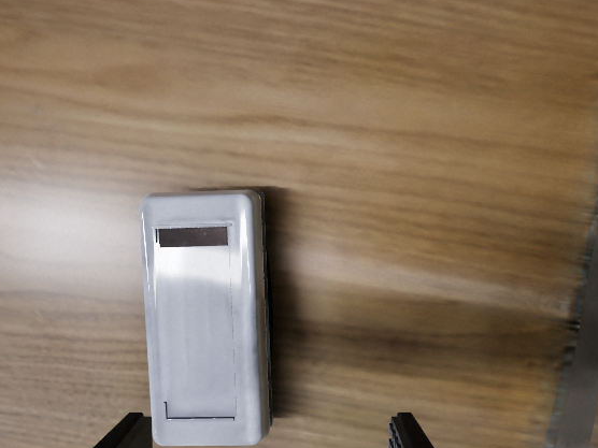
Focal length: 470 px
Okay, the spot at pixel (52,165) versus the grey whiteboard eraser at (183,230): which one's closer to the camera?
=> The grey whiteboard eraser at (183,230)
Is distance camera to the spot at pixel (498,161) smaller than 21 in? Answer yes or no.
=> Yes
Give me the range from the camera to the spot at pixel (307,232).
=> 8.8 in
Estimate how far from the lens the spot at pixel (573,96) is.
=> 8.3 in
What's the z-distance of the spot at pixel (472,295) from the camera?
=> 8.7 in
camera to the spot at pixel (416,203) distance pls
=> 8.6 in
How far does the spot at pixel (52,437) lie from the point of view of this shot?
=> 9.4 in
